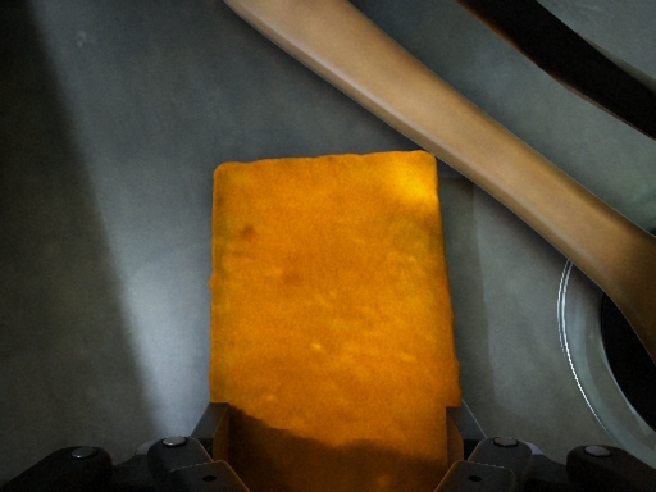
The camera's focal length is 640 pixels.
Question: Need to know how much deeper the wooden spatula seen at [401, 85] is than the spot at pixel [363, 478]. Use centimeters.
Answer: 6.2

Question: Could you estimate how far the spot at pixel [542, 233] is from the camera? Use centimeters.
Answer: 21.9

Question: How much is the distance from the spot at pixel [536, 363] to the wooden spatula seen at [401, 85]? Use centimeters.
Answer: 10.8

